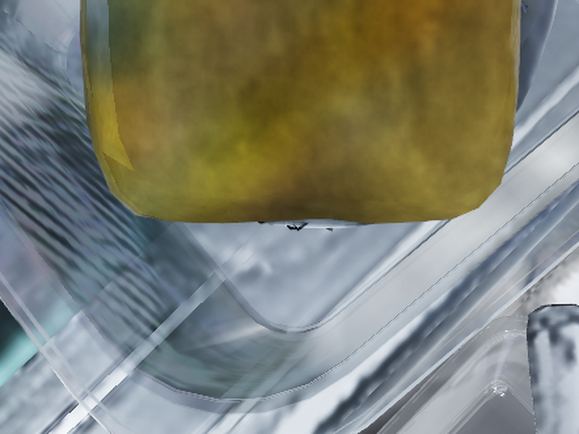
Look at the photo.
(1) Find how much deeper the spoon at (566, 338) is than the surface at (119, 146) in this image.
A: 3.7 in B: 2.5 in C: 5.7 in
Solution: C: 5.7 in
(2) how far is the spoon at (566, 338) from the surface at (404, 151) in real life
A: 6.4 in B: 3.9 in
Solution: A: 6.4 in
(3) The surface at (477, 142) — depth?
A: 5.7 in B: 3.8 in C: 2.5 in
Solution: A: 5.7 in
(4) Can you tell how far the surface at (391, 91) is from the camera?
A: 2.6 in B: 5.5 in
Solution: B: 5.5 in
